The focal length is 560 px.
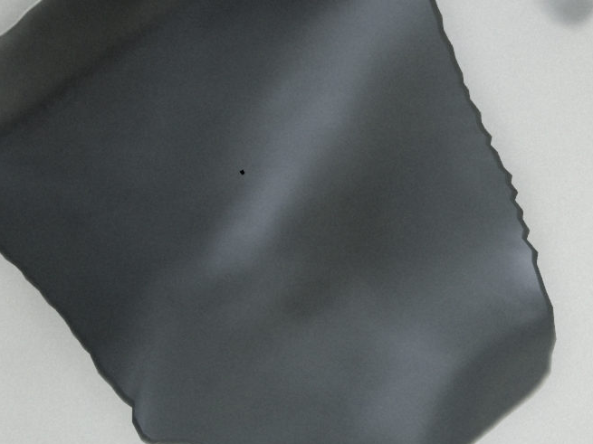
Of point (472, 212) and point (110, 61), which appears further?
point (472, 212)

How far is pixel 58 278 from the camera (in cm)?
14.7

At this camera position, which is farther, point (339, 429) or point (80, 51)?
point (339, 429)

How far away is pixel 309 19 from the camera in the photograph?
0.141 metres

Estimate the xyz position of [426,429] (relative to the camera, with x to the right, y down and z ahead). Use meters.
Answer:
(0.042, 0.066, 0.179)

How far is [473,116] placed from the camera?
0.154 meters

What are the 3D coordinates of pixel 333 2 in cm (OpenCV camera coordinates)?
(0.9, -5.5, 14.1)

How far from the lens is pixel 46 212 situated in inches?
5.53

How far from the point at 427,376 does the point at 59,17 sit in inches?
5.75

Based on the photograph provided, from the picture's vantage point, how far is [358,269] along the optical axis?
0.519 ft

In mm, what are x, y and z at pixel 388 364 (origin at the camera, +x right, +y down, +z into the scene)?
(28, 43, 169)

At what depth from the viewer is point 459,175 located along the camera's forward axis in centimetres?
15.8

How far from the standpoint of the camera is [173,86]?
14.0cm

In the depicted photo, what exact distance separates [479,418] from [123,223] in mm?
127

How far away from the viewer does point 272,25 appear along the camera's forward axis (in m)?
0.140

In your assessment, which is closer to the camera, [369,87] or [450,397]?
[369,87]

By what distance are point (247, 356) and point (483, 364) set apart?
0.073 meters

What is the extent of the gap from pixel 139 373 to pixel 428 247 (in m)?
0.089

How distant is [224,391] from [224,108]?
0.269ft

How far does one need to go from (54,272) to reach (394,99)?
9.9 cm

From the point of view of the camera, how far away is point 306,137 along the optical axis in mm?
145
